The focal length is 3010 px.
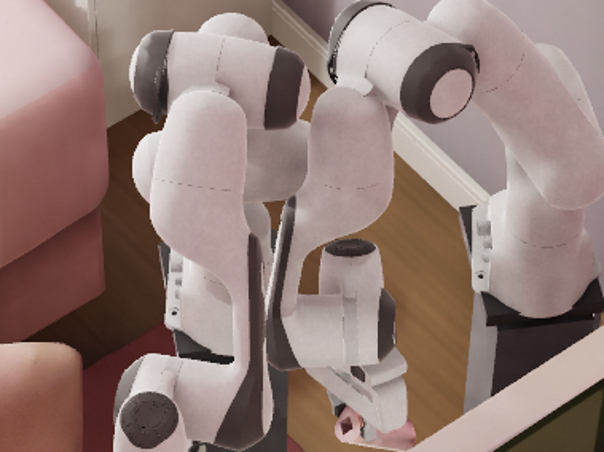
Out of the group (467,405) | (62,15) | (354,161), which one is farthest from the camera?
(62,15)

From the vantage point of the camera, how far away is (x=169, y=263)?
14.109 feet

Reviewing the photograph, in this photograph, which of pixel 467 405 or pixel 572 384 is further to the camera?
pixel 467 405

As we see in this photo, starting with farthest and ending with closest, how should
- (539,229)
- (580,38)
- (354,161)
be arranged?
(580,38), (539,229), (354,161)

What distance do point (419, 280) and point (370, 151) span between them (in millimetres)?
1763

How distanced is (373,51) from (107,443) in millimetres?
1668

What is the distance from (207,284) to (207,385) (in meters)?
0.555

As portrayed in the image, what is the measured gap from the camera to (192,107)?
3564 mm

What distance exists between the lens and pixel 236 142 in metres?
3.573

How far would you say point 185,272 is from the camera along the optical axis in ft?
13.741

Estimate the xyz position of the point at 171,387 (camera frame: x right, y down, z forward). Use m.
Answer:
(-0.155, 0.192, 3.568)

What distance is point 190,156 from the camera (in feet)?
11.660

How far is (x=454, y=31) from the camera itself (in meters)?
3.804

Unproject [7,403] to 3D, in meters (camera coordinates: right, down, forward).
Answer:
(-0.439, 0.265, 4.472)

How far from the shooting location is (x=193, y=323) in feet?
13.775

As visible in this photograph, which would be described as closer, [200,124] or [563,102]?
[200,124]

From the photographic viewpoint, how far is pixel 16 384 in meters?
4.454

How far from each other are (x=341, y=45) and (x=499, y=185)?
1.699 metres

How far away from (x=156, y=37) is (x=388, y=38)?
302 mm

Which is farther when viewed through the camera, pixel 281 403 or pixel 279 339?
pixel 281 403

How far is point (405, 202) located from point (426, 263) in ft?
0.486

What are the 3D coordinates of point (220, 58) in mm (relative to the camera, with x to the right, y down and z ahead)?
(-98, -203, 3633)

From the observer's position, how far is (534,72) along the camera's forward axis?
3891mm
